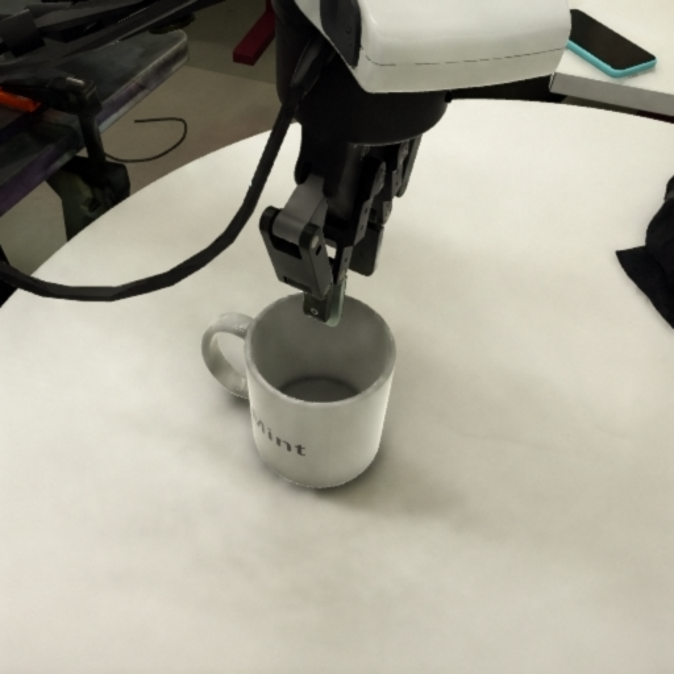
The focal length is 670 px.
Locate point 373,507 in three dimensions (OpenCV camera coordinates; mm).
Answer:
(22, 105, 413)

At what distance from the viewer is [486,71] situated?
0.640 feet

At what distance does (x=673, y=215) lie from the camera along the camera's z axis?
1.876ft

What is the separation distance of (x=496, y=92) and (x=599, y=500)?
0.910 meters

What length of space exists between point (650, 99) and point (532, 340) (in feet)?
1.377

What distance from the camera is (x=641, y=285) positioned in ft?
1.784

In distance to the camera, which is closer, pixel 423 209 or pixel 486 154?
pixel 423 209

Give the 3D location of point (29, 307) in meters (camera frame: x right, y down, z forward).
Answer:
(-0.229, -0.022, 0.502)

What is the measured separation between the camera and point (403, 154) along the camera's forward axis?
32.1 cm

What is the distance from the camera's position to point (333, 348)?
0.437 meters

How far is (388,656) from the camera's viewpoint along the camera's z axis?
360mm

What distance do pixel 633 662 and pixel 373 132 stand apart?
0.311 metres

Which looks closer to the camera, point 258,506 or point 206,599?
point 206,599

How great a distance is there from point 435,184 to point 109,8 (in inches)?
17.64

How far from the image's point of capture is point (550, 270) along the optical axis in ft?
1.813

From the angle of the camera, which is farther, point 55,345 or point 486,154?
point 486,154

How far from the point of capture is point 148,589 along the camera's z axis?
376mm
